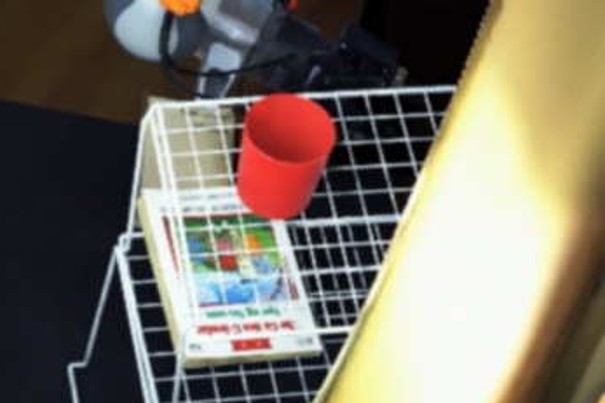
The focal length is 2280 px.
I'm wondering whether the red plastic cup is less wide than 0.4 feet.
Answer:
yes
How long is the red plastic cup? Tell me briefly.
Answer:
The longest measurement of the red plastic cup is around 0.3 feet.
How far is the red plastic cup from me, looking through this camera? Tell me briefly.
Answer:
Along the camera's viewing axis, the red plastic cup is 6.3 feet out.
